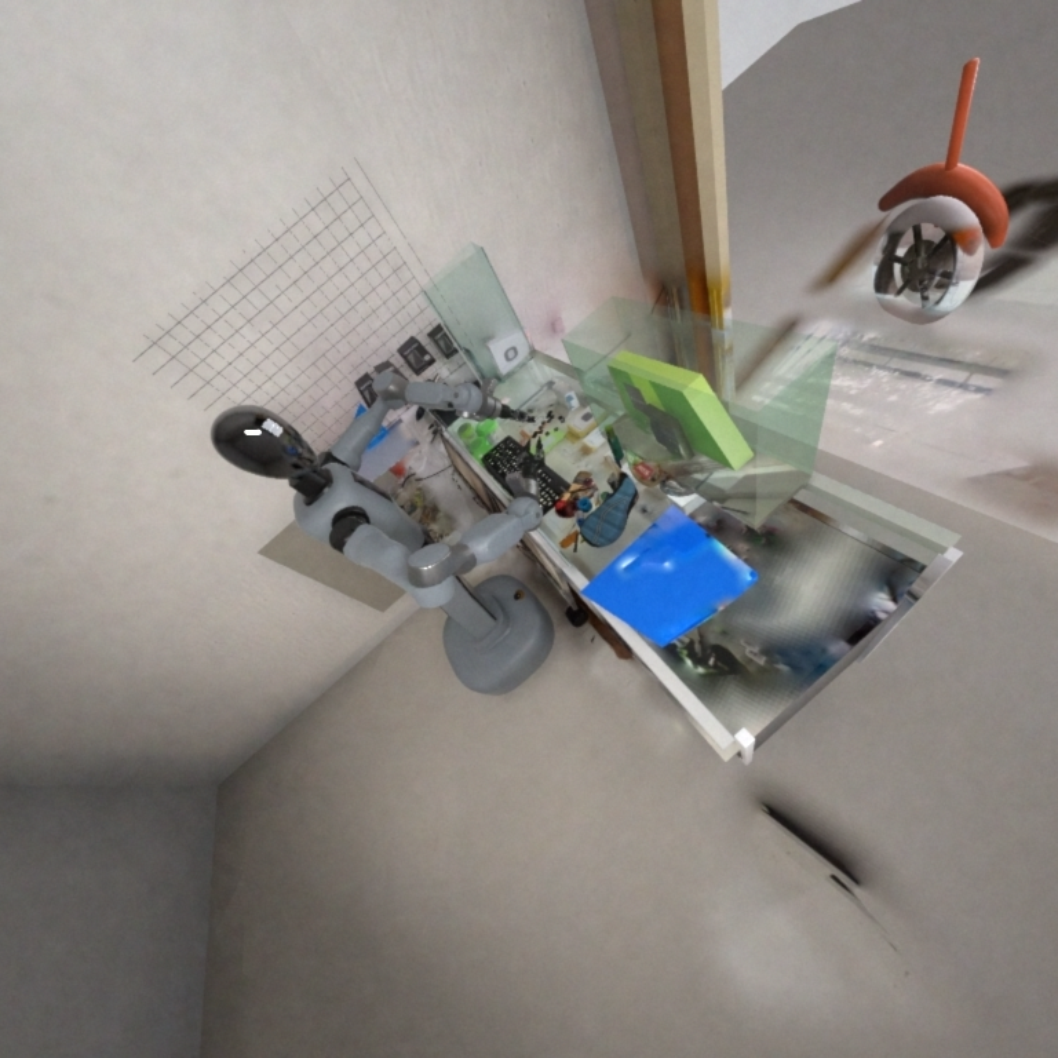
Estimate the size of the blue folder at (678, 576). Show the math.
Real size ≈ 29.9 cm
Opposite edges: (628, 624), (717, 540)
Apparent size = √((717 − 628)² + (624 − 540)²) = 122 px
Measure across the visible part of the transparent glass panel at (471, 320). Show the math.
Real size ≈ 29.1 cm
Opposite edges: (449, 336), (507, 297)
Apparent size = √((507 − 449)² + (336 − 297)²) = 70 px
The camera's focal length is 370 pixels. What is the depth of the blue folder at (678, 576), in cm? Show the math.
Depth = focal length × real size / apparent size = 370 × 29.9 / 122 = 90.7 cm
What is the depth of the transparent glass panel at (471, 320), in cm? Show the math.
Depth = focal length × real size / apparent size = 370 × 29.1 / 70 = 153.8 cm
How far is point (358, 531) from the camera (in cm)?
97.1
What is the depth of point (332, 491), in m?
1.069
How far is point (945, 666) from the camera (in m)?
1.299
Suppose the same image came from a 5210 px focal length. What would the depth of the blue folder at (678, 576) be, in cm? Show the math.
Depth = focal length × real size / apparent size = 5210 × 29.9 / 122 = 1276.9 cm
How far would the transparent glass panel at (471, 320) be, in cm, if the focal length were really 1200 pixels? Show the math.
Depth = focal length × real size / apparent size = 1200 × 29.1 / 70 = 498.9 cm
